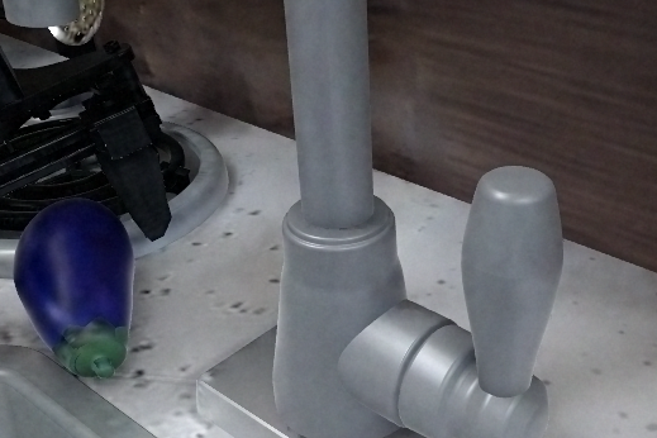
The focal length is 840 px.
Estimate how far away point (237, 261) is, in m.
0.334
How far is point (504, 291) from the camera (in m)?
0.174
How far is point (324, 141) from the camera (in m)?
0.195
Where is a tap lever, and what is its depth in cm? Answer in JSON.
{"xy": [524, 280], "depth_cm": 17.3}
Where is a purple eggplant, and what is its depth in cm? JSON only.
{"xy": [86, 334], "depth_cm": 26.0}
